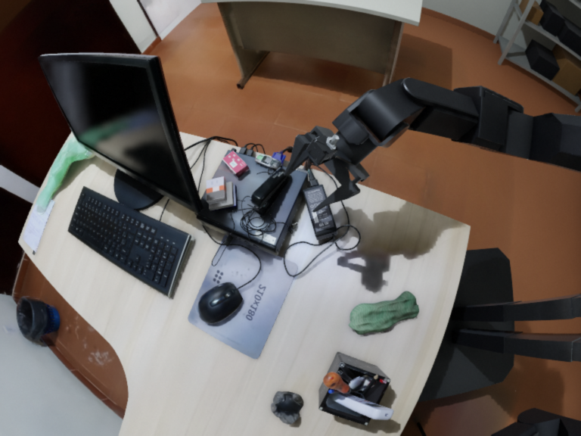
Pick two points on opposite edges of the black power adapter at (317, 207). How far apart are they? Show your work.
Physical span ≈ 14.1 cm
Endpoints: (308, 175), (327, 237)
Span in pixels = √((327 - 308)² + (237 - 175)²) = 65 px
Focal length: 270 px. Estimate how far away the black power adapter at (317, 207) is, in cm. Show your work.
Depth = focal length · physical span / span in pixels = 270 · 14.1 / 65 = 58.6 cm
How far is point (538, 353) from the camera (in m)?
0.388
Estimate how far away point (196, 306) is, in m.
0.511
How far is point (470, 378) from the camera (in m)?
0.791
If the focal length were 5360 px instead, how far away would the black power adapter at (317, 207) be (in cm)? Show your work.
Depth = focal length · physical span / span in pixels = 5360 · 14.1 / 65 = 1162.7 cm
